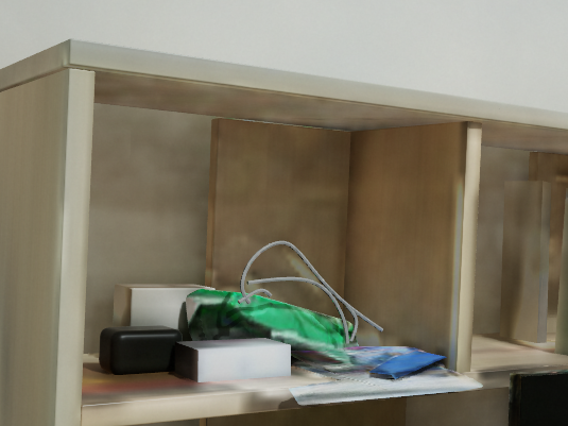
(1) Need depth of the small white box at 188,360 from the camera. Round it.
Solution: The distance between the lens and the small white box at 188,360 is 82 cm.
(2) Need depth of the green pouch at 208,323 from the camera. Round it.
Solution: The distance between the lens and the green pouch at 208,323 is 88 cm.
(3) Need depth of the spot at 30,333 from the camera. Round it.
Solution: The distance between the lens and the spot at 30,333 is 75 cm.
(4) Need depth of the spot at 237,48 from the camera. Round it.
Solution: The distance between the lens and the spot at 237,48 is 103 cm.
